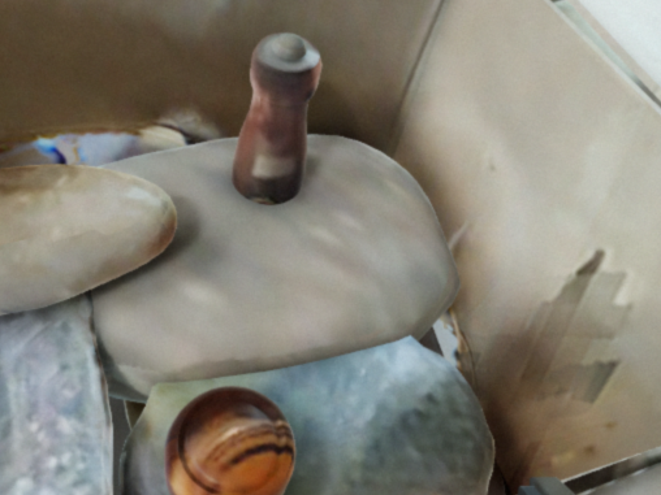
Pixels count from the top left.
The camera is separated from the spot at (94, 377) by 0.355 meters.
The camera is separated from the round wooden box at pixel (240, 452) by 0.331 meters.
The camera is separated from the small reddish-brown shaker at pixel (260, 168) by 0.415 meters.
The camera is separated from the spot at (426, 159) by 0.519 meters.
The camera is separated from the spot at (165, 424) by 0.373 meters.
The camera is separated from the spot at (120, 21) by 0.371 meters.
